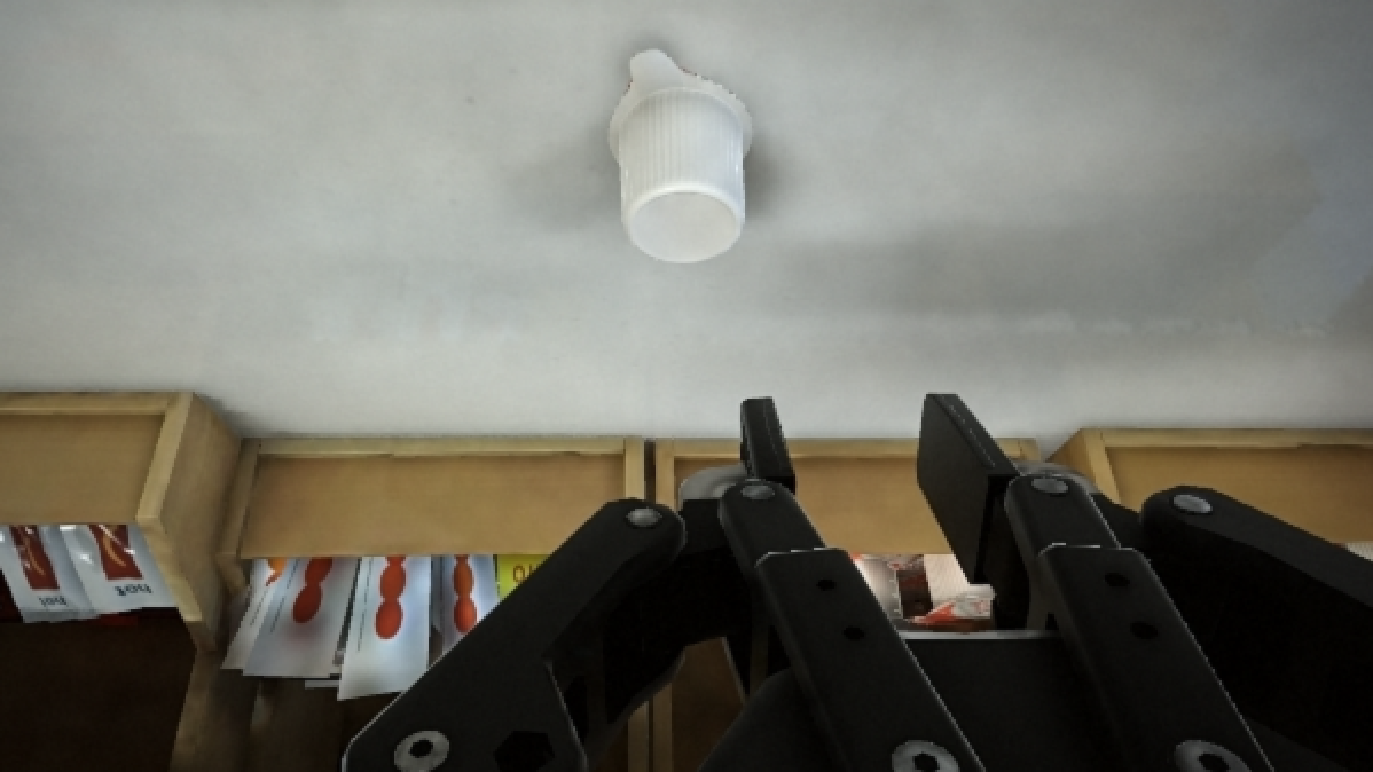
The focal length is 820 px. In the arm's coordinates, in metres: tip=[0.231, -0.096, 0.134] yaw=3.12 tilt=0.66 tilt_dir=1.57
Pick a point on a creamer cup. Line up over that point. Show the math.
Creamer cup: at (677, 221)
Going straight down, the gripper lands at: (808, 163)
Gap right in the image ≈ -0.034 m
Gap up in the image ≈ 0.012 m (measured in the arm's xy plane; from this camera angle, the point appears below the landing spot)
Image right, in the arm's axes = (cos(yaw), sin(yaw)) = (cos(3.12), sin(3.12)) = (-1.000, 0.022)
Image up, in the arm's axes = (-sin(yaw), cos(yaw)) = (-0.022, -1.000)
Move = gap right × image right + gap up × image up = -0.034 × (-1.000, 0.022) + 0.012 × (-0.022, -1.000) = (0.034, -0.013) m
New position = tip + move = (0.231, -0.096) + (0.034, -0.013) = (0.265, -0.109) m
Distance to move = √(0.034² + (-0.013)²) = 0.036 m
Lined up before moving (within 0.02 m)? 0.036 ≥ 0.02, so no
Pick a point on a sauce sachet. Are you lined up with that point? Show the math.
Sauce sachet: at (393, 624)
Going straight down, the gripper lands at: (808, 163)
Gap right in the image ≈ -0.148 m
Gap up in the image ≈ -0.159 m
Image right, in the arm's axes = (cos(yaw), sin(yaw)) = (cos(3.12), sin(3.12)) = (-1.000, 0.022)
Image up, in the arm's axes = (-sin(yaw), cos(yaw)) = (-0.022, -1.000)
Move = gap right × image right + gap up × image up = -0.148 × (-1.000, 0.022) + (-0.159) × (-0.022, -1.000) = (0.151, 0.156) m
New position = tip + move = (0.231, -0.096) + (0.151, 0.156) = (0.382, 0.060) m
Distance to move = √(0.151² + 0.156²) = 0.217 m
Lined up (within 0.02 m)? 0.217 ≥ 0.02, so no
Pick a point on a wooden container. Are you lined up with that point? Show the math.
Wooden container: at (477, 505)
Going straight down, the gripper lands at: (808, 163)
Gap right in the image ≈ -0.119 m
Gap up in the image ≈ -0.154 m
Image right, in the arm's axes = (cos(yaw), sin(yaw)) = (cos(3.12), sin(3.12)) = (-1.000, 0.022)
Image up, in the arm's axes = (-sin(yaw), cos(yaw)) = (-0.022, -1.000)
Move = gap right × image right + gap up × image up = -0.119 × (-1.000, 0.022) + (-0.154) × (-0.022, -1.000) = (0.122, 0.151) m
New position = tip + move = (0.231, -0.096) + (0.122, 0.151) = (0.353, 0.055) m
Distance to move = √(0.122² + 0.151²) = 0.194 m
Lined up (within 0.02 m)? 0.194 ≥ 0.02, so no
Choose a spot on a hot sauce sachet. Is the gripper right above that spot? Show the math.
Hot sauce sachet: at (24, 550)
Going straight down, the gripper lands at: (808, 163)
Gap right in the image ≈ -0.279 m
Gap up in the image ≈ -0.132 m
Image right, in the arm's axes = (cos(yaw), sin(yaw)) = (cos(3.12), sin(3.12)) = (-1.000, 0.022)
Image up, in the arm's axes = (-sin(yaw), cos(yaw)) = (-0.022, -1.000)
Move = gap right × image right + gap up × image up = -0.279 × (-1.000, 0.022) + (-0.132) × (-0.022, -1.000) = (0.282, 0.126) m
New position = tip + move = (0.231, -0.096) + (0.282, 0.126) = (0.513, 0.030) m
Distance to move = √(0.282² + 0.126²) = 0.309 m
Lined up (within 0.02 m)? 0.309 ≥ 0.02, so no
